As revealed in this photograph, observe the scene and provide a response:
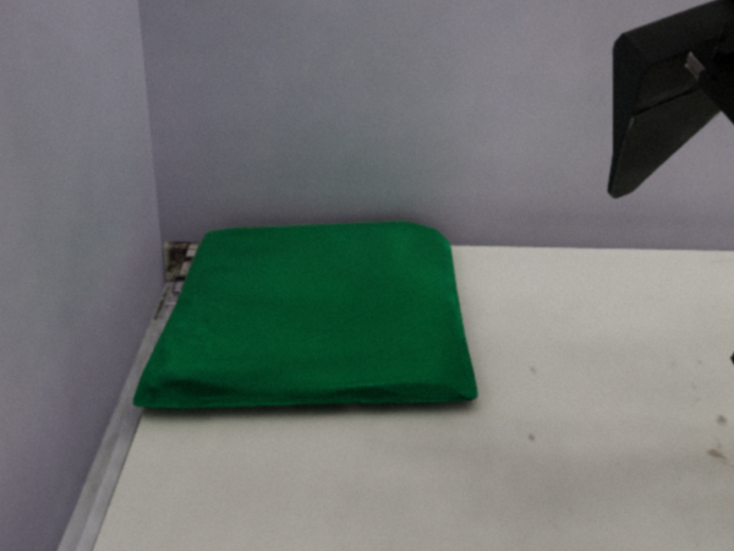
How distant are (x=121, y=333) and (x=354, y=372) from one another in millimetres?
177

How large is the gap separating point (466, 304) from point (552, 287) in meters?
0.066

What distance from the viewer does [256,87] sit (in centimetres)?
60.5

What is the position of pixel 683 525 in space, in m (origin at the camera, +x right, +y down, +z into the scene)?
(0.144, 0.114, 0.386)

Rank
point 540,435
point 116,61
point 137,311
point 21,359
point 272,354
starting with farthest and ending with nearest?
point 137,311 → point 116,61 → point 272,354 → point 540,435 → point 21,359

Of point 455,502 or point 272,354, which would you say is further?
point 272,354

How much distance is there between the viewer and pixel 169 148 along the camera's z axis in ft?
2.056

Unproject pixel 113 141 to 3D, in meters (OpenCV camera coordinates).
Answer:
(-0.159, -0.084, 0.526)

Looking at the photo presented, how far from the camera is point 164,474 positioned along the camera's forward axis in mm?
407

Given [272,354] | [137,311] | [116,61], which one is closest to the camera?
[272,354]

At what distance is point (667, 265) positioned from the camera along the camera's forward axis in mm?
611

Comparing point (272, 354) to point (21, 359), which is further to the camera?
point (272, 354)

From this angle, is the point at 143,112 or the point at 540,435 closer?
the point at 540,435

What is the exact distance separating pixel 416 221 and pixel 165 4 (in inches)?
9.47

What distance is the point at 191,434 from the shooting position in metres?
0.433

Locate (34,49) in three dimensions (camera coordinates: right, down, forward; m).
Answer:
(-0.156, -0.106, 0.396)

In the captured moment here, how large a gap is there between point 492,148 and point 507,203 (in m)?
0.047

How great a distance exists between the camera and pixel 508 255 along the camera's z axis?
61.8cm

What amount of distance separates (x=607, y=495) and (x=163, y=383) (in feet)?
0.773

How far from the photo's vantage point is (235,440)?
430 mm

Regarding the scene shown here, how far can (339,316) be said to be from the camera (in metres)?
0.522

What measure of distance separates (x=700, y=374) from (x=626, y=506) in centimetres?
13.0

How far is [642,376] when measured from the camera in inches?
19.23
